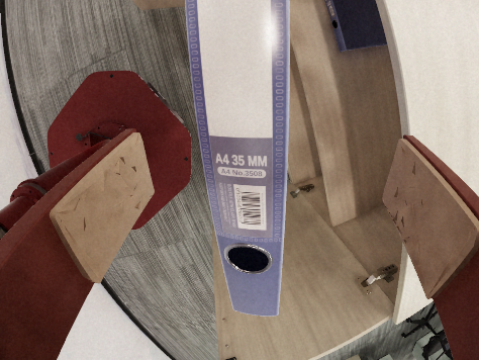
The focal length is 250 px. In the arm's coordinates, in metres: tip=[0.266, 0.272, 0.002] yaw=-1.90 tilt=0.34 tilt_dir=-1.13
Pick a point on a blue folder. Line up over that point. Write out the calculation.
Blue folder: pixel (256, 51)
Spot straight below the gripper: (252, 146)
Error right in the picture ~ 0.000 m
Error up in the picture ~ 0.036 m
Picture right, in the arm's axes = (cos(yaw), sin(yaw)) = (cos(-1.90), sin(-1.90)) = (-0.323, -0.946)
Picture up, in the arm's axes = (-sin(yaw), cos(yaw)) = (0.946, -0.323)
Move = error right * picture right + error up * picture up = 0.000 * (-0.323, -0.946) + 0.036 * (0.946, -0.323) = (0.034, -0.012) m
New position = tip + move = (0.266, 0.272) + (0.034, -0.012) = (0.300, 0.260) m
Distance to move = sqrt(0.034**2 + (-0.012)**2) = 0.036 m
Lined up before the move (within 0.02 m)? 0.036 >= 0.02, so no
